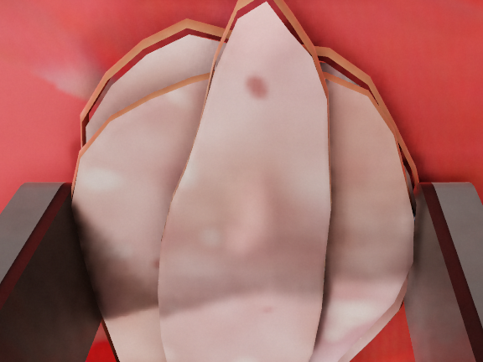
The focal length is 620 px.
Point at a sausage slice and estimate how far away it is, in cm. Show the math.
Pixel: (264, 111)
Edges: (180, 176), (331, 190)
Span in pixels = sqrt((331 - 180)^2 + (190 - 176)^2) = 152 px
Actual span ≈ 1.7 cm
Depth = focal length * actual span / span in pixels = 620 * 1.7 / 152 = 6.9 cm
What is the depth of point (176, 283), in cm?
8.0
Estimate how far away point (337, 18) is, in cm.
7.7
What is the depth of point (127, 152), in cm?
7.3
